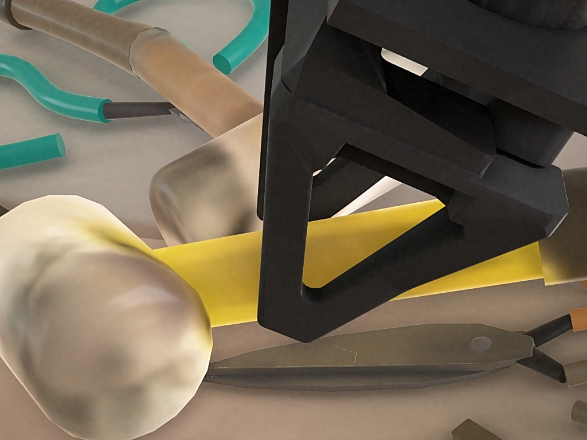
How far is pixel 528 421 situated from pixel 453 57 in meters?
0.105

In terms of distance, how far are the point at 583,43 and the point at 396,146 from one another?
45 millimetres

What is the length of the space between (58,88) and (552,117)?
287 mm

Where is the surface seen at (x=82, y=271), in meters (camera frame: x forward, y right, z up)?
(0.343, -0.051, -0.012)

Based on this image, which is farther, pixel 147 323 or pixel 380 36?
pixel 147 323

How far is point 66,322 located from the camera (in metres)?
0.335

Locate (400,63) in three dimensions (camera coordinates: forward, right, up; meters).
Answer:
(0.410, 0.031, 0.045)

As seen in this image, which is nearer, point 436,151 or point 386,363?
point 436,151

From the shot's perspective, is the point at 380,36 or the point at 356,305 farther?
the point at 356,305

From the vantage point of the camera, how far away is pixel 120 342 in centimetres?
34.1

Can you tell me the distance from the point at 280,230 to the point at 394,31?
0.070m

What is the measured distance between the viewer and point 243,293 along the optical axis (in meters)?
0.356

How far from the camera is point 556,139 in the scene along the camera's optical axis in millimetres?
302

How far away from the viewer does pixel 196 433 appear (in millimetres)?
359

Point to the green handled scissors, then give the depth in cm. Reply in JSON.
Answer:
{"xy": [94, 107], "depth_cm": 50.5}

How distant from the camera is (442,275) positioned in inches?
12.62

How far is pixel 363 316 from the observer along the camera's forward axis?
38.0 cm

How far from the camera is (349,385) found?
0.353 meters
